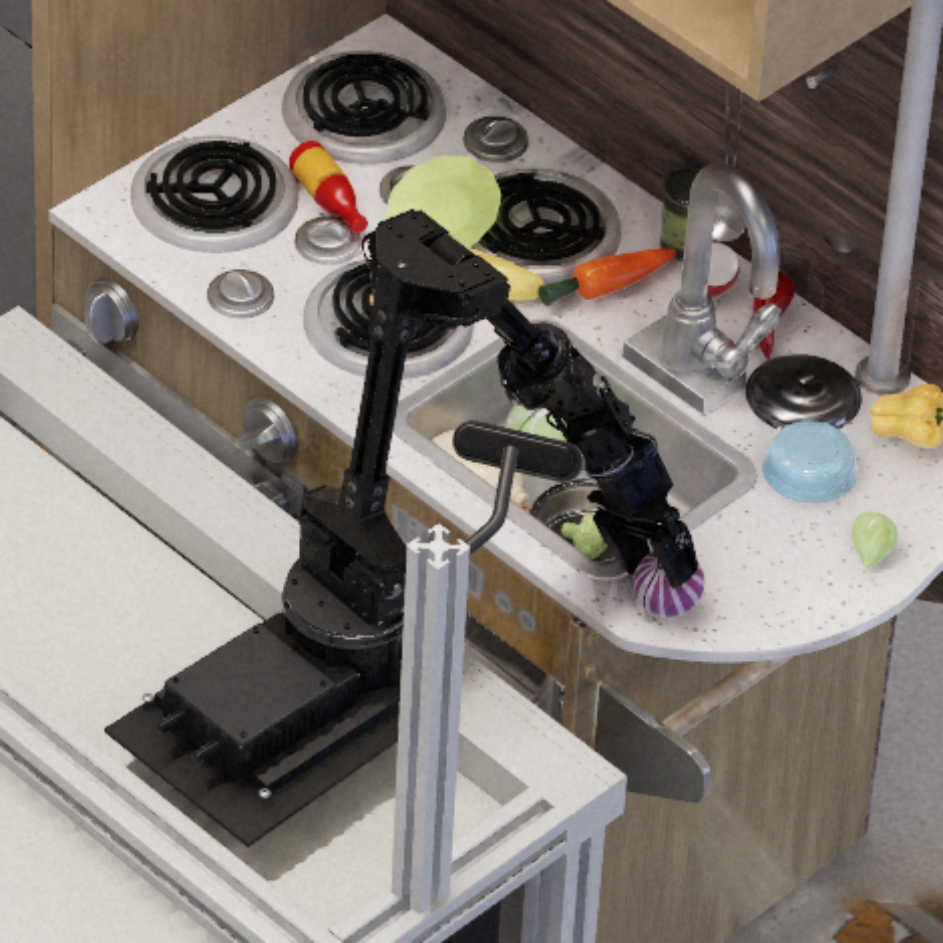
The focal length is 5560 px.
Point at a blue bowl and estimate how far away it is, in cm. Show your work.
Pixel: (793, 469)
Edge pixels: (762, 461), (856, 461)
Apparent size = 856 - 762 = 94 px
Actual size ≈ 7.5 cm
Depth = focal length × actual size / apparent size = 5560 × 7.5 / 94 = 443.6 cm
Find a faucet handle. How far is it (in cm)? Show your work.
Pixel: (730, 352)
Edge pixels: (717, 369), (763, 305)
Apparent size = √((763 - 717)² + (369 - 305)²) = 79 px
Actual size ≈ 6.4 cm
Depth = focal length × actual size / apparent size = 5560 × 6.4 / 79 = 450.4 cm
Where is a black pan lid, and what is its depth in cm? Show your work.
Pixel: (817, 399)
Edge pixels: (746, 393), (860, 389)
Apparent size = √((860 - 746)² + (393 - 389)²) = 114 px
Actual size ≈ 9.3 cm
Depth = focal length × actual size / apparent size = 5560 × 9.3 / 114 = 453.6 cm
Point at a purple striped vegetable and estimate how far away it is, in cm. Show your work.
Pixel: (676, 604)
Edge pixels: (633, 578), (701, 595)
Apparent size = √((701 - 633)² + (595 - 578)²) = 70 px
Actual size ≈ 5.4 cm
Depth = focal length × actual size / apparent size = 5560 × 5.4 / 70 = 428.9 cm
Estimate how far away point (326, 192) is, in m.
4.605
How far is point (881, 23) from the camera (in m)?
4.150
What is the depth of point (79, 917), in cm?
406.2
